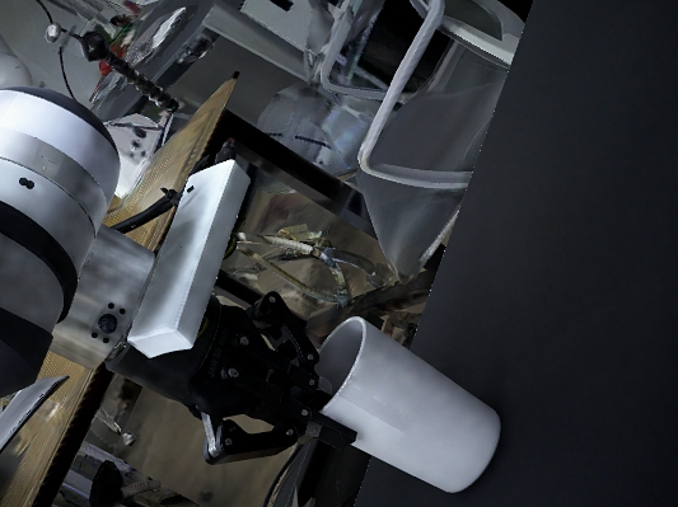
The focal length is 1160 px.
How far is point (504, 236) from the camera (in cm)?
98.4
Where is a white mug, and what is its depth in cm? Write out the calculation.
Position in the image: (372, 393)
Edges: (370, 454), (432, 366)
Size in the image = √((432 − 370)² + (454 − 366)²) = 108 px
Actual size ≈ 7.6 cm
Distance from the camera = focal length × actual size / size in the image = 1160 × 7.6 / 108 = 81.6 cm
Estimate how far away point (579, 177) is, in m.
0.921
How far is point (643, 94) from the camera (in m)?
0.900
